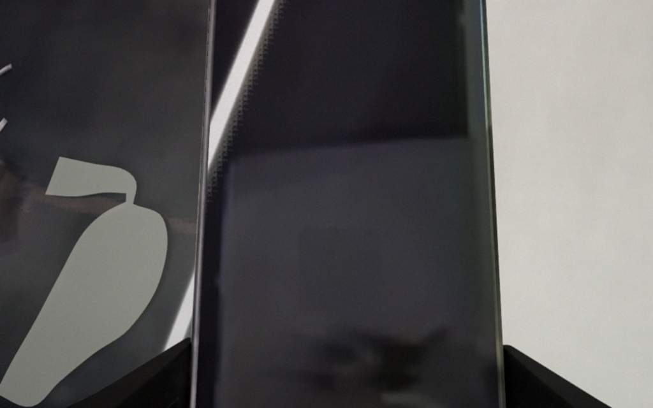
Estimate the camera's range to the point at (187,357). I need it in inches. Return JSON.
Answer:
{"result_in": 4.0}
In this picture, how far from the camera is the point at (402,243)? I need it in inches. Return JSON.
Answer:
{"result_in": 4.2}
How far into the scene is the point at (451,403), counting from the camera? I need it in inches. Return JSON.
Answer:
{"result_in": 4.0}
